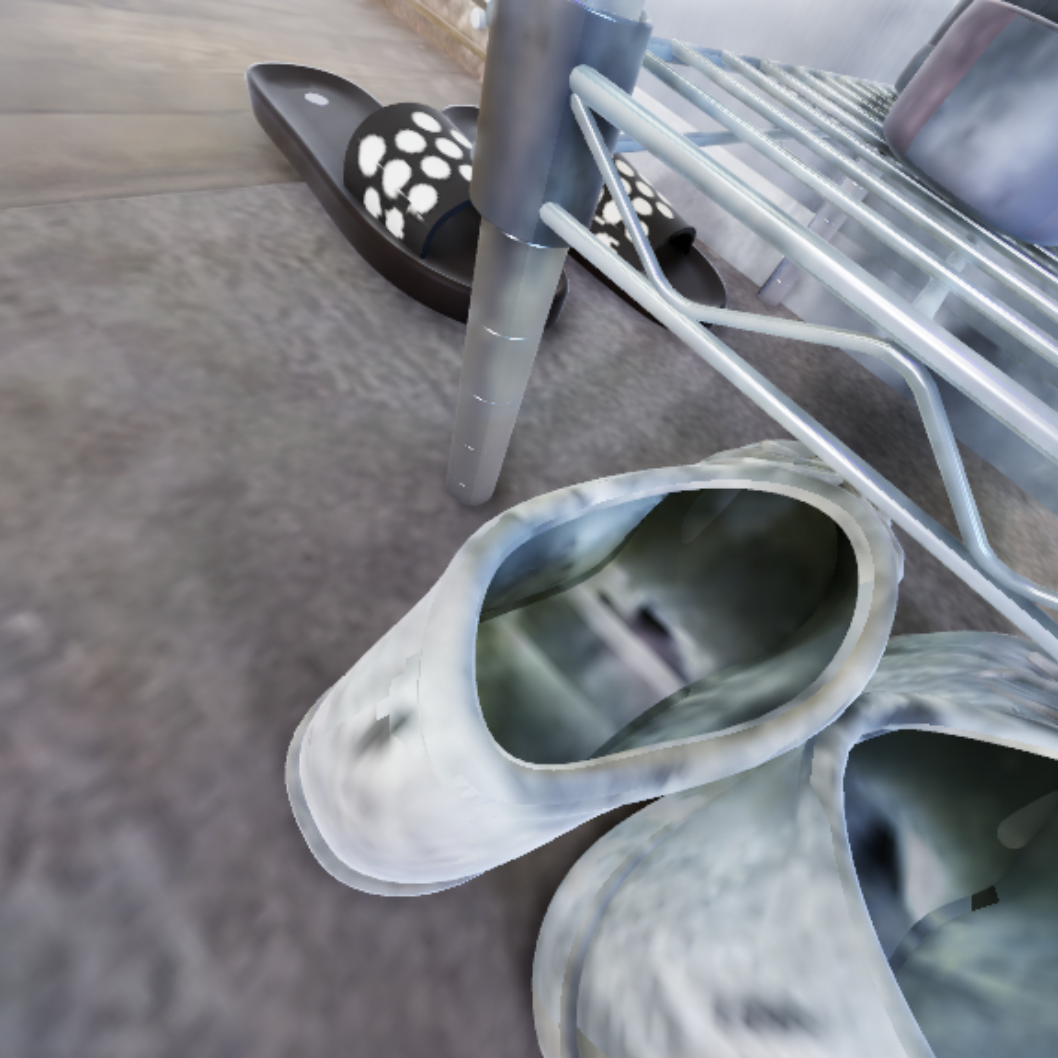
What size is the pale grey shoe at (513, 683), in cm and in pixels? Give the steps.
Real size ≈ 14.7 cm
Edges: (286, 774), (894, 533)
Apparent size = √((894 - 286)² + (774 - 533)²) = 654 px
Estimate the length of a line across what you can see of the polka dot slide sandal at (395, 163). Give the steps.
Real size ≈ 9.3 cm
Edges: (330, 216), (449, 121)
Apparent size = √((449 - 330)² + (216 - 121)²) = 152 px
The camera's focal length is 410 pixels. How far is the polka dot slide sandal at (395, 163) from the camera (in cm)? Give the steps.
Depth = focal length × real size / apparent size = 410 × 9.3 / 152 = 25.1 cm
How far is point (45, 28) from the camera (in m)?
0.288
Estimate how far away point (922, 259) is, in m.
0.078
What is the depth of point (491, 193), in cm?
8.8
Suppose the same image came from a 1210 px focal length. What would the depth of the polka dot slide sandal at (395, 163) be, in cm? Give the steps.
Depth = focal length × real size / apparent size = 1210 × 9.3 / 152 = 74.0 cm
